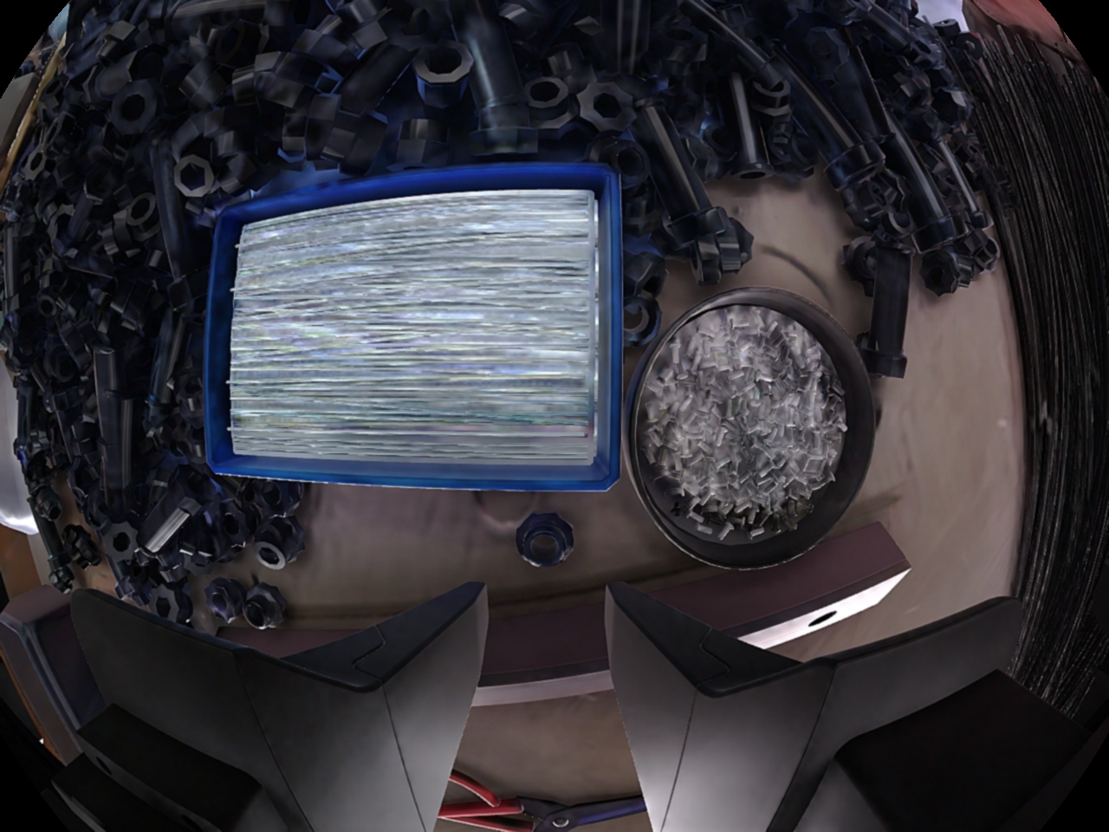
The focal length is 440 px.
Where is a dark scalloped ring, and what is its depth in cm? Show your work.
Location: (541, 522)
Opposite edges: (515, 538), (573, 538)
Size in pixels = 573 - 515 = 58 px
Actual size: about 1.8 cm
Depth = focal length * actual size / size in pixels = 440 * 1.8 / 58 = 13.7 cm
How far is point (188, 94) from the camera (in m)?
0.066
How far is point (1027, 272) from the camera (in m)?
0.121
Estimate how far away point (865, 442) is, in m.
0.123
